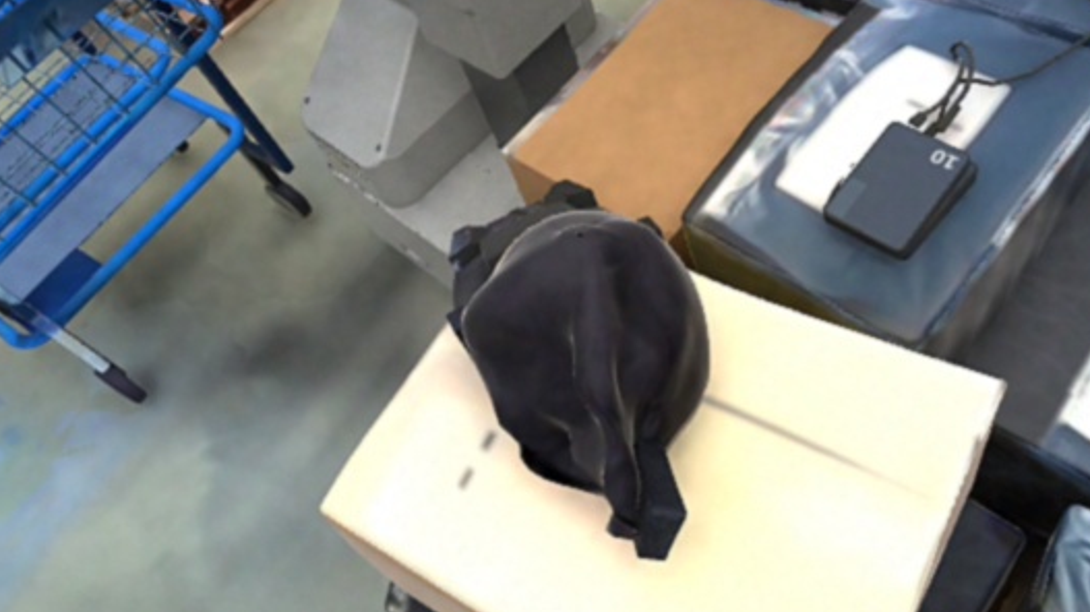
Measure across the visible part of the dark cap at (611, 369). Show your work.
Real size ≈ 15.4 cm
Opposite edges: (498, 425), (706, 323)
Size in the image = √((706 − 498)² + (425 − 323)²) = 232 px
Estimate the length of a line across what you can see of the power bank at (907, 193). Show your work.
Real size ≈ 7.6 cm
Opposite edges: (862, 158), (934, 215)
Size in the image = √((934 − 862)² + (215 − 158)²) = 92 px
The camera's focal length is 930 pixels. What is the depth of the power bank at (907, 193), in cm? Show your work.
Depth = focal length × real size ÷ size in the image = 930 × 7.6 ÷ 92 = 76.8 cm
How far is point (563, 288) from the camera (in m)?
0.55
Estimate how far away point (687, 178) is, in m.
0.90
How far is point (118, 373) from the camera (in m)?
1.59
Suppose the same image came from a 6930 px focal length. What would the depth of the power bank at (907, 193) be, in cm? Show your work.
Depth = focal length × real size ÷ size in the image = 6930 × 7.6 ÷ 92 = 572.5 cm
